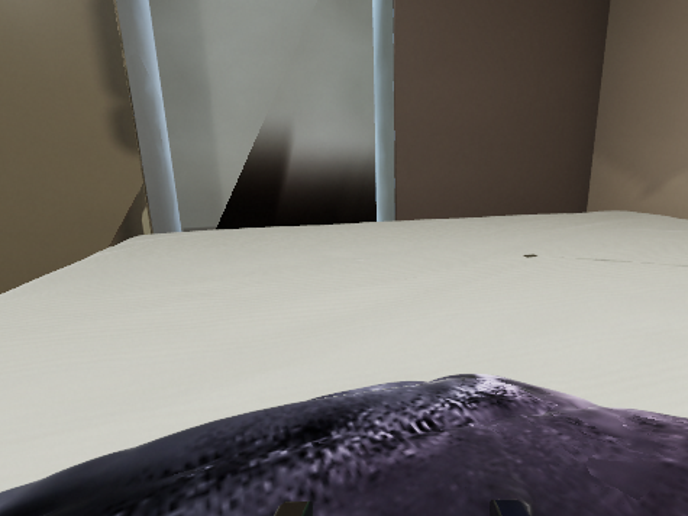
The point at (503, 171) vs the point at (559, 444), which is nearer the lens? the point at (559, 444)
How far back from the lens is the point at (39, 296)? 63.3 centimeters
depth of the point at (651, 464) 10.9 centimeters
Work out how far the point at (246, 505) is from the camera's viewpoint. 12.4 centimeters
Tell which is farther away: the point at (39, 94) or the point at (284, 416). the point at (39, 94)
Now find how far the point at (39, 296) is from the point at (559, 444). 72.8 centimeters
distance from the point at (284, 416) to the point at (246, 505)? 4.2 centimeters
